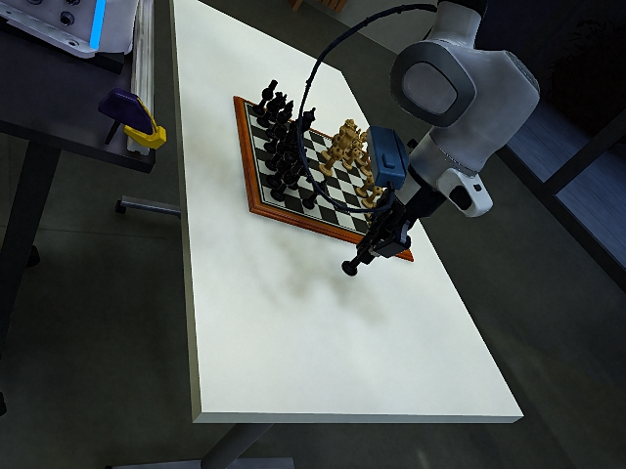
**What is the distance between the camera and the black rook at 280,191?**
approx. 834 millimetres

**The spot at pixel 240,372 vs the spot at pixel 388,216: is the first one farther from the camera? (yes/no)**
no

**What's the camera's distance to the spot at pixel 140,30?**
approx. 764 millimetres

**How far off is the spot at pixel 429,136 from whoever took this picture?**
approx. 633 millimetres

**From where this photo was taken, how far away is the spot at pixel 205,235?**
approx. 695 millimetres

